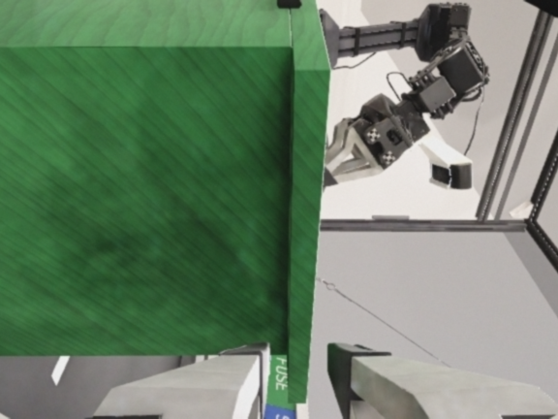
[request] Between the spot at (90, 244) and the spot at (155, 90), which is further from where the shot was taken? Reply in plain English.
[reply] My answer is the spot at (90, 244).
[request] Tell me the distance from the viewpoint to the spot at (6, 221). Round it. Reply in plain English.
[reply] The depth is 13 centimetres.
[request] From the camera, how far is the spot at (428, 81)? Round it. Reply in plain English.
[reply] Maybe 52 centimetres.
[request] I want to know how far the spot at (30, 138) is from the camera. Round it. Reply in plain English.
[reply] I'd say 11 centimetres.
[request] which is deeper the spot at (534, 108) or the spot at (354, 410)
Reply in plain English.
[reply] The spot at (534, 108), I'd say.
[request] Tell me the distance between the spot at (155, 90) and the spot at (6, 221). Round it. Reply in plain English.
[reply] It comes to 7 centimetres.
